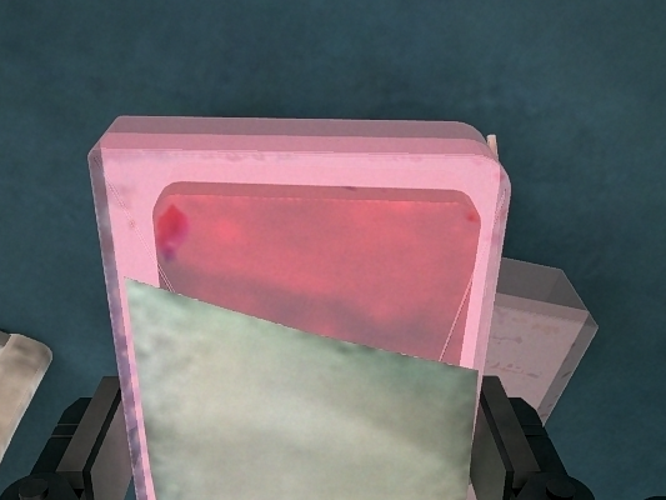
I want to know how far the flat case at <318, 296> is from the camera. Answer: Roughly 0.143 m
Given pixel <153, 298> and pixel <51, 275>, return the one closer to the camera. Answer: Pixel <153, 298>
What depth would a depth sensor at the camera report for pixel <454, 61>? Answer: Roughly 0.194 m
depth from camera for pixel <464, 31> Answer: Roughly 0.190 m
